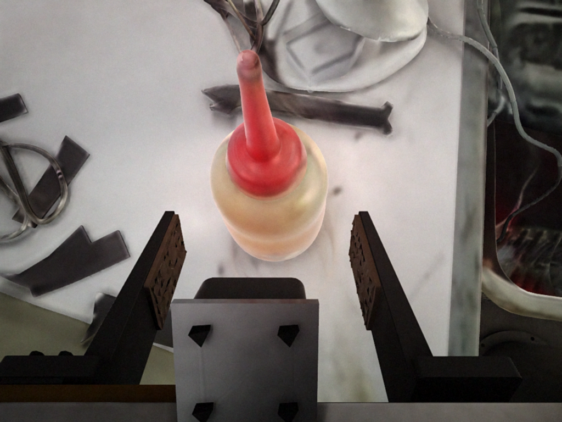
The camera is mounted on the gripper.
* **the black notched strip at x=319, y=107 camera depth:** 27.3 centimeters.
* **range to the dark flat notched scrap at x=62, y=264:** 24.7 centimeters.
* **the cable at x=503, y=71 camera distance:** 28.6 centimeters.
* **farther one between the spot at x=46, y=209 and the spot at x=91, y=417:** The spot at x=46, y=209.
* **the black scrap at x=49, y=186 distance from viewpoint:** 26.2 centimeters.
